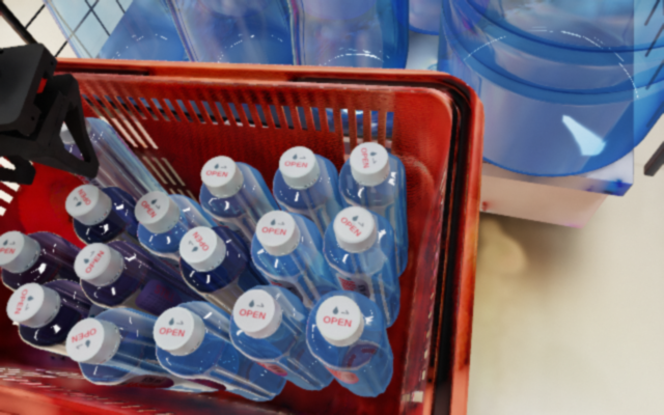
**Estimate the real-world distance between the surface at (24, 105) and the surface at (110, 92).
A) 204 millimeters B) 400 millimeters**
A)

**what depth is the surface at (32, 109) at
A) 167 millimeters B) 462 millimeters C) 278 millimeters D) 101 millimeters**
C)

**closer one? the surface at (46, 209) / the surface at (470, 334)
A) the surface at (470, 334) B) the surface at (46, 209)**
A)

**Find the depth of the surface at (258, 300).
A) 975 millimeters B) 191 millimeters C) 567 millimeters D) 329 millimeters**
D)

